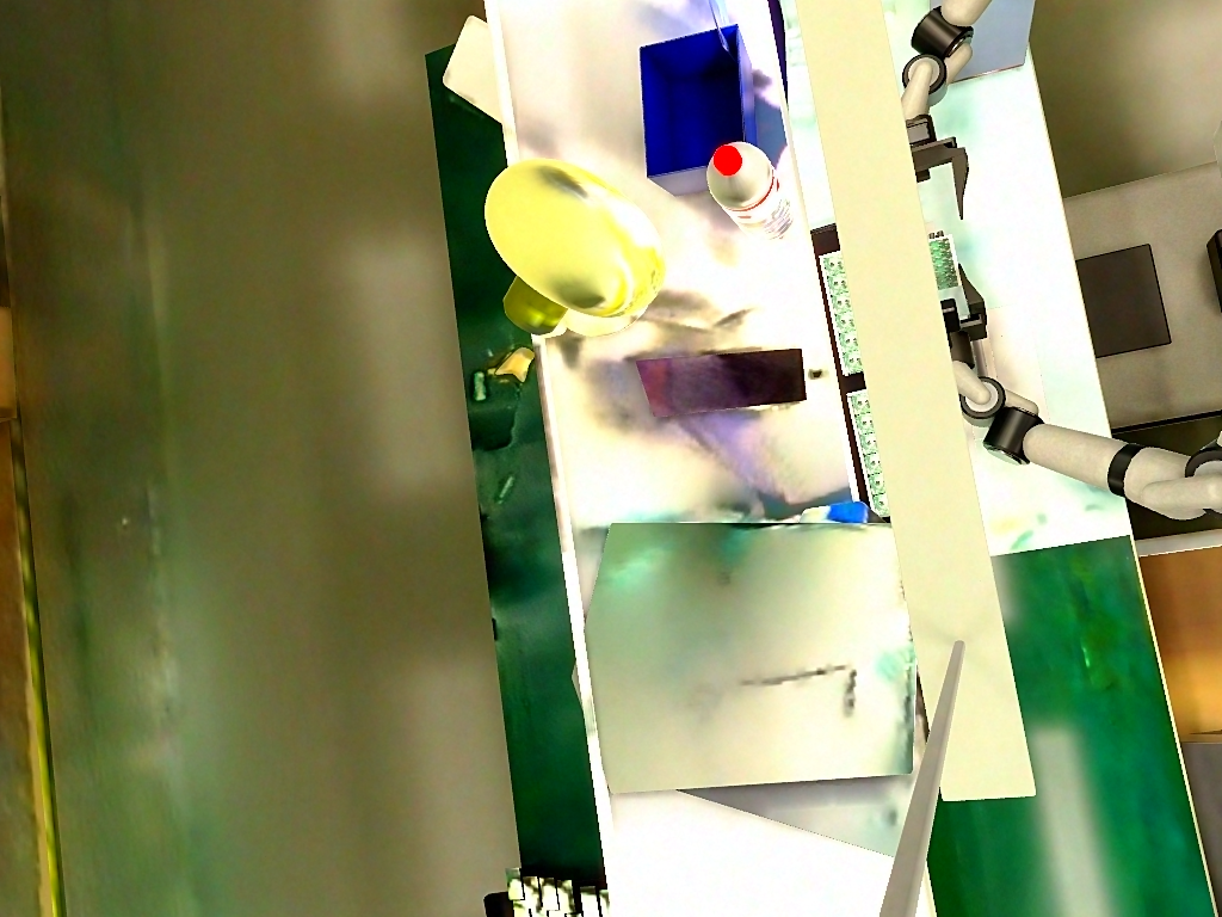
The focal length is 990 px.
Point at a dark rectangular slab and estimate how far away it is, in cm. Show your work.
Pixel: (711, 387)
Opposite edges: (644, 388), (805, 376)
Size in the image = √((805 - 644)² + (388 - 376)²) = 161 px
Actual size ≈ 19.9 cm
Depth = focal length · actual size / size in the image = 990 · 19.9 / 161 = 122.4 cm
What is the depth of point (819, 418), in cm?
116.0
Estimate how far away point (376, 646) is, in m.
2.726
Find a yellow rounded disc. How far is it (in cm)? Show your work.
Pixel: (551, 209)
Opposite edges: (504, 261), (654, 228)
Size in the image = √((654 - 504)² + (261 - 228)²) = 154 px
Actual size ≈ 17.9 cm
Depth = focal length · actual size / size in the image = 990 · 17.9 / 154 = 115.1 cm
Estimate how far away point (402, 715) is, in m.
2.684
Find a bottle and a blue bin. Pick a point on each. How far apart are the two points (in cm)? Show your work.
Bottle: pixel (769, 211), depth ≈ 109.4 cm
Blue bin: pixel (703, 117), depth ≈ 122.7 cm
Offset in the image plane ≈ 16.2 cm
Depth offset = 122.7 - 109.4 = 13.3 cm
Straight-line distance = √(offset in the image plane² + depth offset²) = √(16.2² + 13.3²) = 21.0 cm
